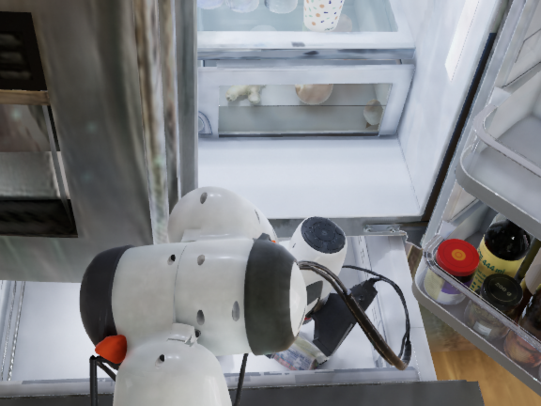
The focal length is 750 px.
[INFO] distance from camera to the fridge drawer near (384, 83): 1.4 m.
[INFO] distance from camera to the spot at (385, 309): 1.4 m.
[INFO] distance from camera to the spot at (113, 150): 1.0 m.
